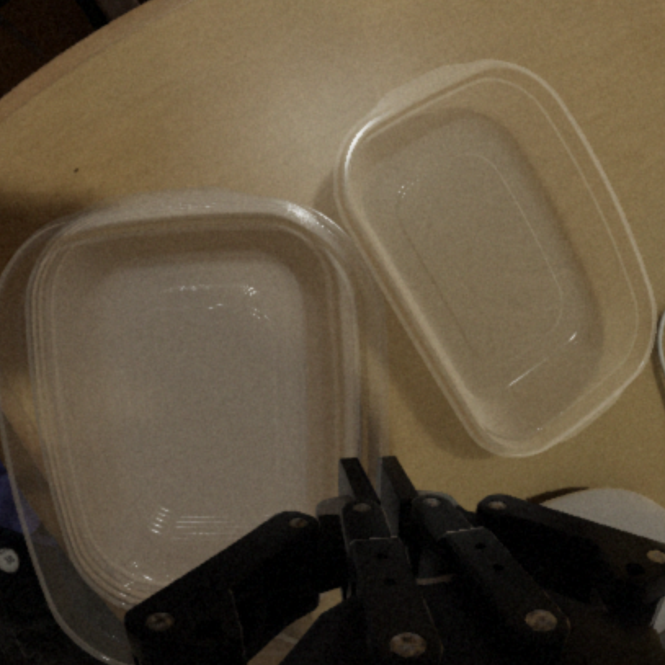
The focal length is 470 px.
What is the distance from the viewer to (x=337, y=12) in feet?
0.823

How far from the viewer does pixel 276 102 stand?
0.254 meters

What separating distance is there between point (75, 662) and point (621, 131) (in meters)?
0.832

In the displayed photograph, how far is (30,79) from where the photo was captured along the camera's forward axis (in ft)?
0.762

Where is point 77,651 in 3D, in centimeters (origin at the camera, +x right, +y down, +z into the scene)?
(-33.1, 41.6, 45.2)

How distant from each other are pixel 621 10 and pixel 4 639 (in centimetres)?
103.1

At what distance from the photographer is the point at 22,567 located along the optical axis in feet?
1.422

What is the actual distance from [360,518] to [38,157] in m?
0.276

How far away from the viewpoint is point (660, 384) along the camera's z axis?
0.311 metres

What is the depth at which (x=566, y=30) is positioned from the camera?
269mm

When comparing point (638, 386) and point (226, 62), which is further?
point (638, 386)

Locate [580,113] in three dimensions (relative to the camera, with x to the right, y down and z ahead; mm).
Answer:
(176, -156, 277)

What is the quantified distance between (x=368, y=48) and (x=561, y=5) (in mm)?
164

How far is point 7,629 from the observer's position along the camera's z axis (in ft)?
1.508

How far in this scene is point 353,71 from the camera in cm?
25.7

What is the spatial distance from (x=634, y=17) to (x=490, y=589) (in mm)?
429

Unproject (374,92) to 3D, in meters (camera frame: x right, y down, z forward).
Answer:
(0.028, -0.145, 0.260)

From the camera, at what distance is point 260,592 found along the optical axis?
9.4cm

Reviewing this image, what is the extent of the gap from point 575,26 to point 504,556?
0.361m
